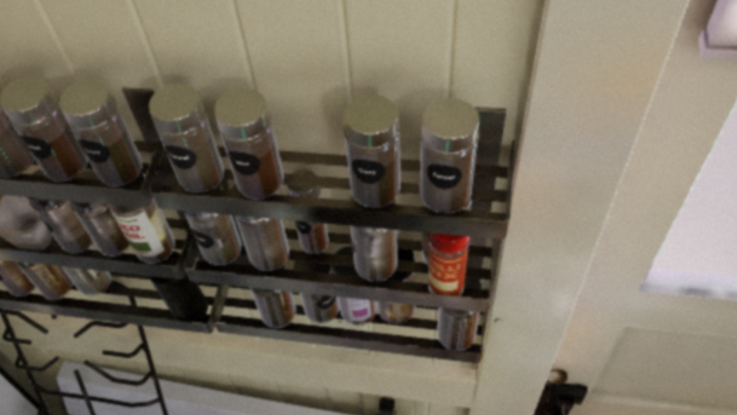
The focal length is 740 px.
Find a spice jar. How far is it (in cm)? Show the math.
Position in the image: (94, 131)
Opposite edges: (76, 82), (127, 183)
Apparent size = sqrt((127 - 76)**2 + (183 - 82)**2) = 113 px
True size ~ 10.1 cm
Depth = focal length * true size / apparent size = 740 * 10.1 / 113 = 66.1 cm
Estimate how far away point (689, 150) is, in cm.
74.8
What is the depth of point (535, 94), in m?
0.562
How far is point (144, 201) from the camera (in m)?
0.663
